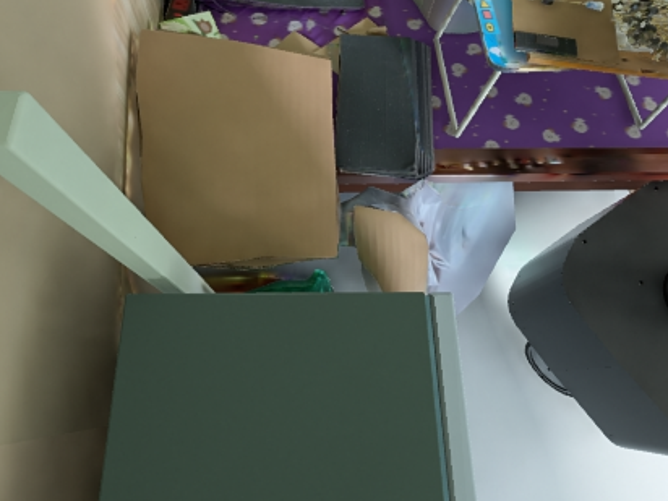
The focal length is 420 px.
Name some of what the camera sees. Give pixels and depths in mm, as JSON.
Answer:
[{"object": "brown sheet", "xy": [239, 143], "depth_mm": 915}, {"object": "curled tan paper", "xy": [386, 231], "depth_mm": 947}]

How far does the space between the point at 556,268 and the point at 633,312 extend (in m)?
0.193

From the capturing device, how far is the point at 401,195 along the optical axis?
1.009 m

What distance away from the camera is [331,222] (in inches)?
35.99

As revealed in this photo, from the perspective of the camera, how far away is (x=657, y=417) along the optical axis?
38.05 inches

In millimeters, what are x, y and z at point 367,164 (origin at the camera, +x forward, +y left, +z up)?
(956, -73, 197)

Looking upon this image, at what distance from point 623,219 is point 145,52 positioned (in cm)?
122.3

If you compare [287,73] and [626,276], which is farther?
[626,276]

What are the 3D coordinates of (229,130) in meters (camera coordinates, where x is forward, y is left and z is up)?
(0.915, 0.234, 0.265)

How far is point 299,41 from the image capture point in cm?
113.2

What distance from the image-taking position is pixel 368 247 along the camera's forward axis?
0.960 meters

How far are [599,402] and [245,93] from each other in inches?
47.29

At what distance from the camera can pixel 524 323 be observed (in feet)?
4.026

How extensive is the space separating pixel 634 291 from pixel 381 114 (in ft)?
2.477

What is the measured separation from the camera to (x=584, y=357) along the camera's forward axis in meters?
1.070

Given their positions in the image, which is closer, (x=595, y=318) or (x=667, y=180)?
(x=595, y=318)

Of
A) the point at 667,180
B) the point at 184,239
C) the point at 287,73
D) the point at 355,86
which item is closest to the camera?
the point at 184,239

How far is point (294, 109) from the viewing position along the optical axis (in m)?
0.955
